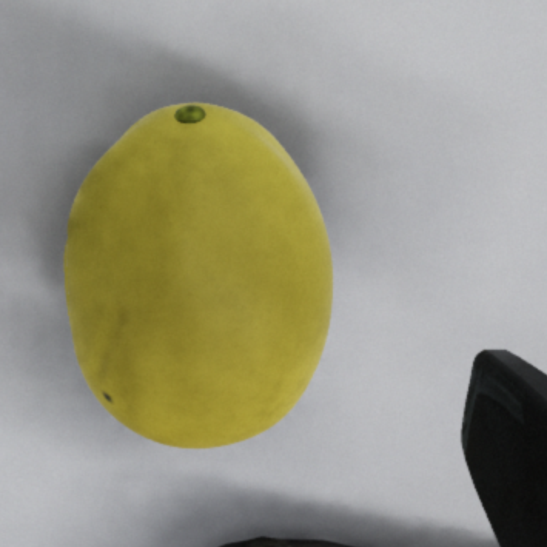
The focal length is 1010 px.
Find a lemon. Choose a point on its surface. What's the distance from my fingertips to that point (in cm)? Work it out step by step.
Where the fingertips would meet: pixel (205, 402), depth ≈ 19.1 cm
Lemon: pixel (184, 276), depth ≈ 20.0 cm
Forward = object depth - fingertip depth = 20.0 - 19.1 = 0.9 cm
Right of the fingertips ≈ -0.4 cm
Down from the fingertips ≈ -2.5 cm
Distance = sqrt(forward^2 + right^2 + down^2) = sqrt(0.9^2 + (-0.4)^2 + (-2.5)^2) = 2.7 cm
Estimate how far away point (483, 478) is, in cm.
17.9
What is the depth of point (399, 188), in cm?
25.4
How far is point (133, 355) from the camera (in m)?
0.213
